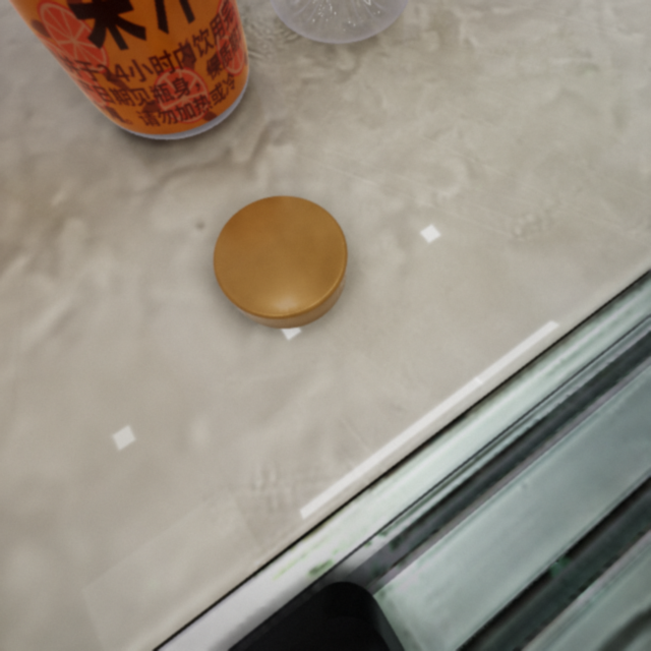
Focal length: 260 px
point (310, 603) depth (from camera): 6 cm.
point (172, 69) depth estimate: 8 cm.
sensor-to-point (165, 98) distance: 8 cm.
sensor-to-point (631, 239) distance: 9 cm.
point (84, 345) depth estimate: 8 cm.
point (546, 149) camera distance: 10 cm.
